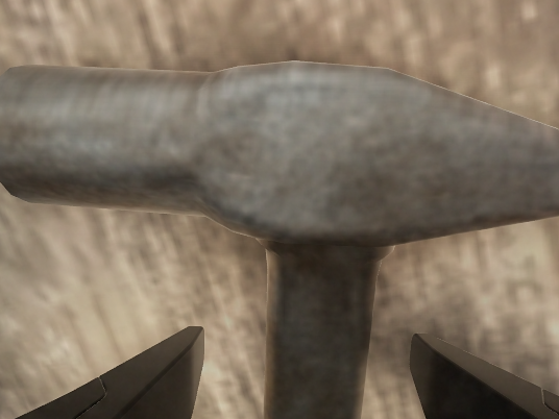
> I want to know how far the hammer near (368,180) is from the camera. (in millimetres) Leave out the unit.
74
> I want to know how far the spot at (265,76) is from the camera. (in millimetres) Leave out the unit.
74
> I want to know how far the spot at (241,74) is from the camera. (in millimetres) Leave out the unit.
76
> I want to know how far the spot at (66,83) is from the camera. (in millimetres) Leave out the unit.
85
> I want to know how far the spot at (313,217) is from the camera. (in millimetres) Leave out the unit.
78
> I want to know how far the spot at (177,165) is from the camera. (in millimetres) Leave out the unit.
81
